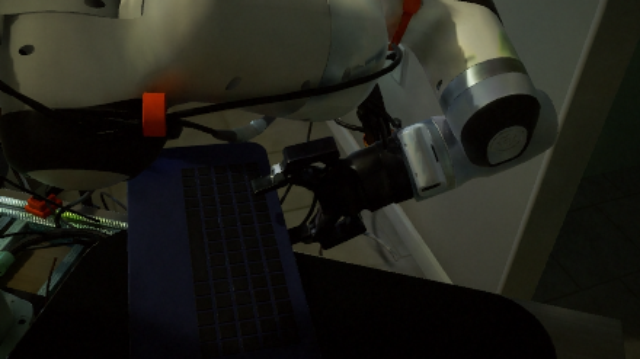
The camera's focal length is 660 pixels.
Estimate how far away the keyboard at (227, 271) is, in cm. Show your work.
Physical size ≈ 17.0 cm
Edges: (128, 290), (295, 259)
Size in the image = √((295 − 128)² + (290 − 259)²) = 170 px
Depth = focal length × physical size / size in the image = 660 × 17.0 / 170 = 66.0 cm
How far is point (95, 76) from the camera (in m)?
0.437
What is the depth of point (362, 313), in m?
0.694
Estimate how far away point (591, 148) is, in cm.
139.6
